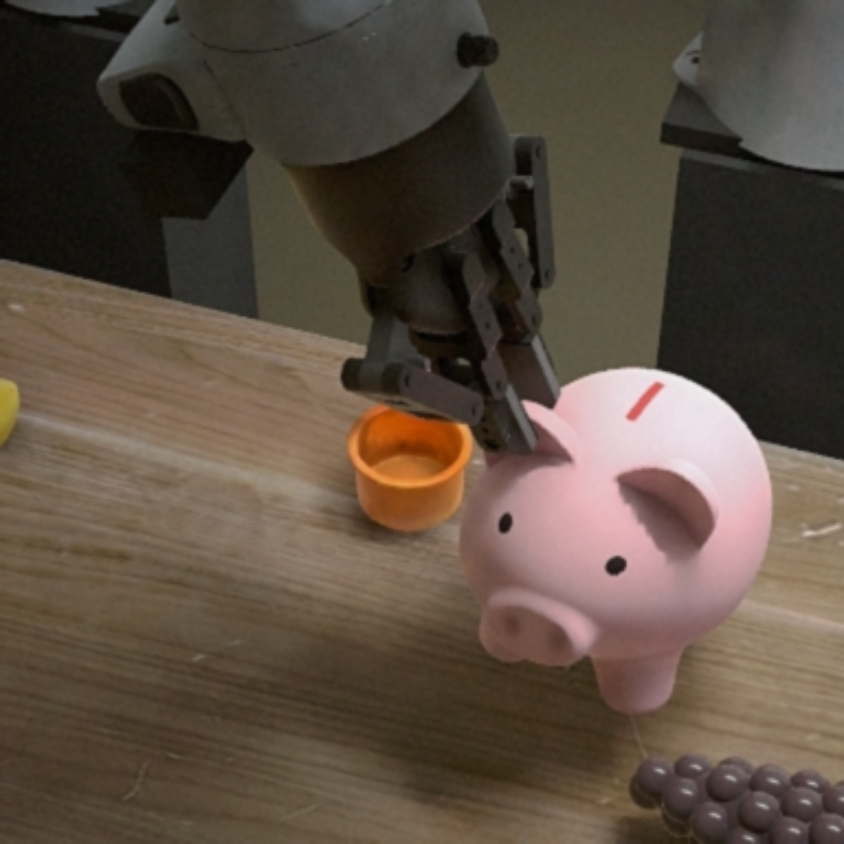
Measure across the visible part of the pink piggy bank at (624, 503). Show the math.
True size ~ 13.3 cm
Endpoints: (554, 665), (679, 376)
Apparent size = sqrt((679 - 554)**2 + (665 - 376)**2) = 315 px
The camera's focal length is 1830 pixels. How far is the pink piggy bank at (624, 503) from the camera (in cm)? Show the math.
Distance = focal length * true size / apparent size = 1830 * 13.3 / 315 = 77.3 cm
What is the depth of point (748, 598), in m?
0.870
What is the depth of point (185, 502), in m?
0.897
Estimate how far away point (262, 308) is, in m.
2.331
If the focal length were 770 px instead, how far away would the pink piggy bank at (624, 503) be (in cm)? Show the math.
Distance = focal length * true size / apparent size = 770 * 13.3 / 315 = 32.5 cm
